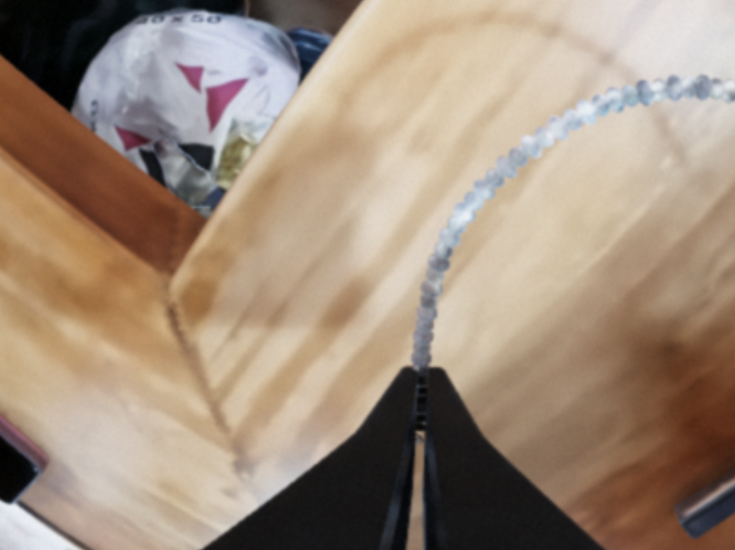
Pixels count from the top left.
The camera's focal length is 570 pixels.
**depth from camera for the surface at 94,108
(Unit: cm) Format: JSON**
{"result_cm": 67}

**Is the surface at 384,481 nearer the camera than the surface at 163,156, or is it the reverse? Format: JSON**
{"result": "surface at 384,481"}

**what's the real distance the surface at 94,108 to the surface at 163,156
(Unit: cm) Format: JSON**
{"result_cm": 13}

**How far off is the surface at 317,492 from the surface at 205,81 (cm)? Format: JSON**
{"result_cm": 67}

